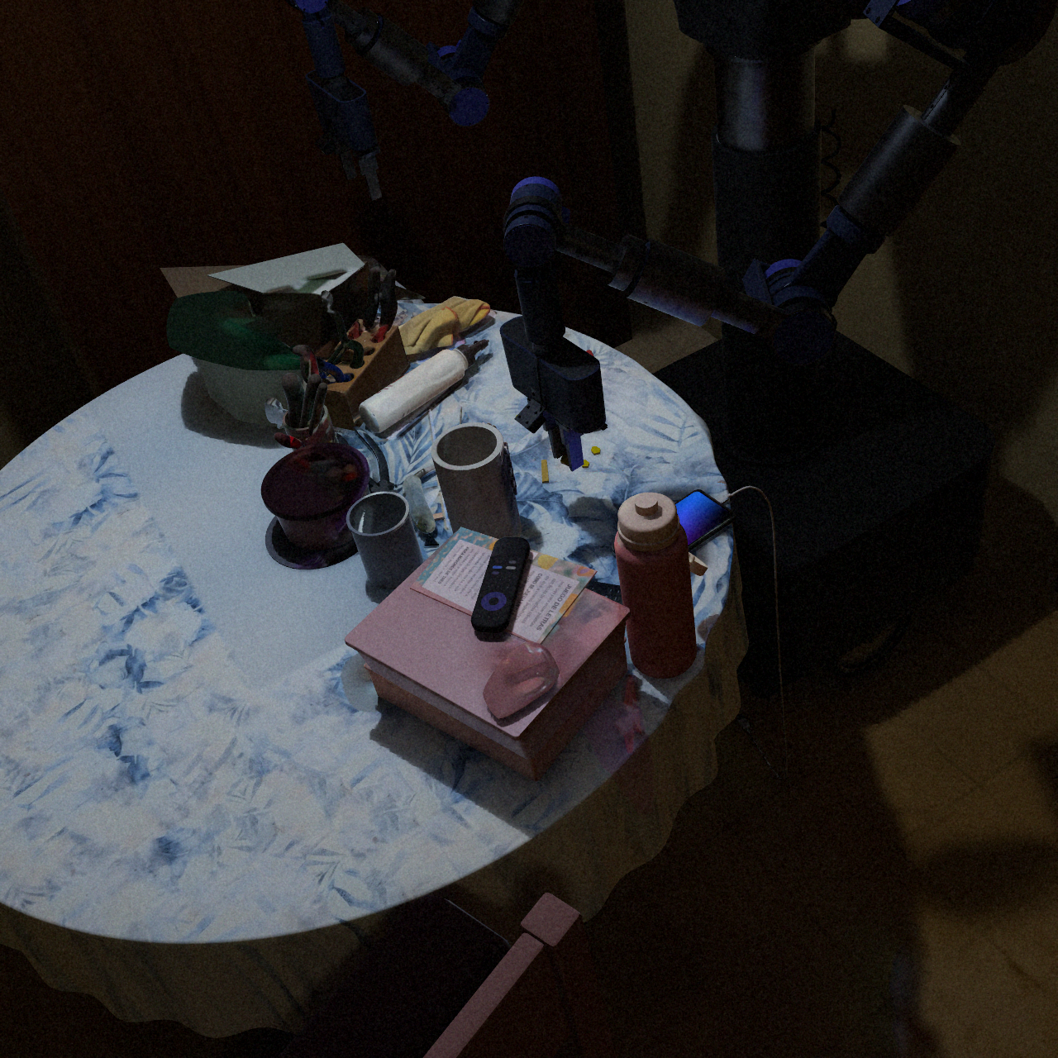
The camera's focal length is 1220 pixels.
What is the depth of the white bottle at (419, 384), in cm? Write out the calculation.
Actual span: about 18.3 cm
Edges: (364, 422), (461, 357)
Span in the image = sqrt((461 - 364)^2 + (422 - 357)^2) = 117 px
Depth = focal length * actual span / span in the image = 1220 * 18.3 / 117 = 190.8 cm
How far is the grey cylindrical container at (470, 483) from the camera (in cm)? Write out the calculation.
Actual span: about 9.5 cm
Edges: (441, 490), (514, 475)
Span in the image = sqrt((514 - 441)^2 + (490 - 475)^2) = 75 px
Depth = focal length * actual span / span in the image = 1220 * 9.5 / 75 = 154.5 cm
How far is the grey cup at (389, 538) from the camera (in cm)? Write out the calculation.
Actual span: about 7.7 cm
Edges: (357, 551), (414, 529)
Span in the image = sqrt((414 - 357)^2 + (551 - 529)^2) = 61 px
Depth = focal length * actual span / span in the image = 1220 * 7.7 / 61 = 154.0 cm
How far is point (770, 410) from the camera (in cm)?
204.6
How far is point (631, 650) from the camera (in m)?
1.417
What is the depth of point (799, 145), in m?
1.736
